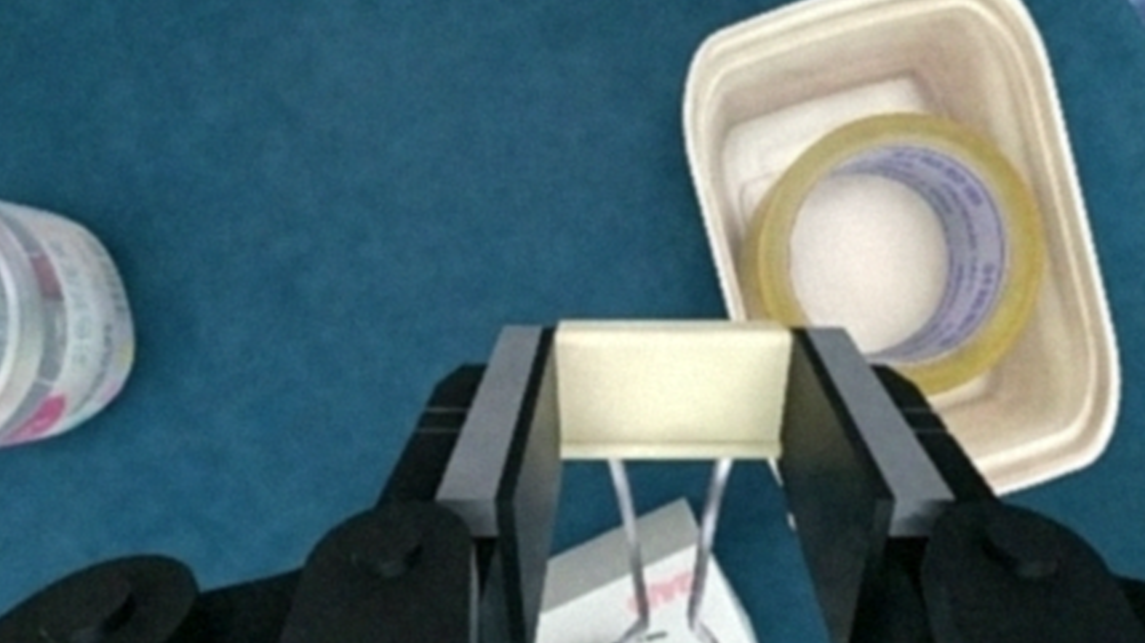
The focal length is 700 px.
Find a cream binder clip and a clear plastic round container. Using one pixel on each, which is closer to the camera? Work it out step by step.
Cream binder clip: pixel (732, 398), depth ≈ 9.4 cm
Clear plastic round container: pixel (81, 278), depth ≈ 26.9 cm
Compare the depths: 9.4 < 26.9
Answer: cream binder clip
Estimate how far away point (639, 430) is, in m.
0.096
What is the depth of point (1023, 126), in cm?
25.7
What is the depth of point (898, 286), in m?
0.299
